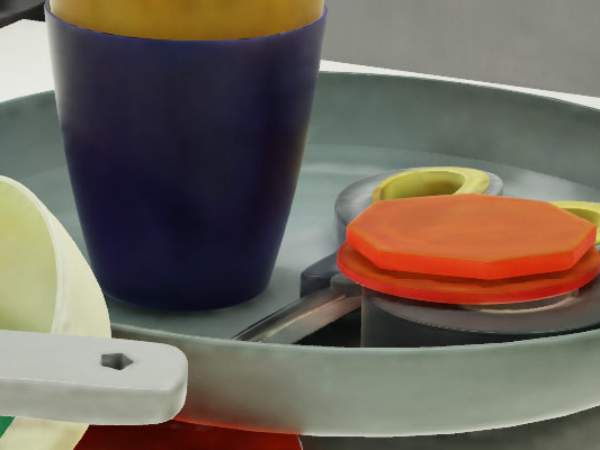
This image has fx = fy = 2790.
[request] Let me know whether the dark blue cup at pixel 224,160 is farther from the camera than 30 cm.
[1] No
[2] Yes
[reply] 2
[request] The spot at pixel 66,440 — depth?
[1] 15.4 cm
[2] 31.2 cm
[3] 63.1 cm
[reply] 3
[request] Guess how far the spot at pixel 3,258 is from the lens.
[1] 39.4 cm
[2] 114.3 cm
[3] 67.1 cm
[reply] 3
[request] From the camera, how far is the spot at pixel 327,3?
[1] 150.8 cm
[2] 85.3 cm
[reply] 1
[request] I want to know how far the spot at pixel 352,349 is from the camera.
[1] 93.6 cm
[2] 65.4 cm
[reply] 2
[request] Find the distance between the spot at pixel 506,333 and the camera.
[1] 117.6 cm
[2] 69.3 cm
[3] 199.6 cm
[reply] 2
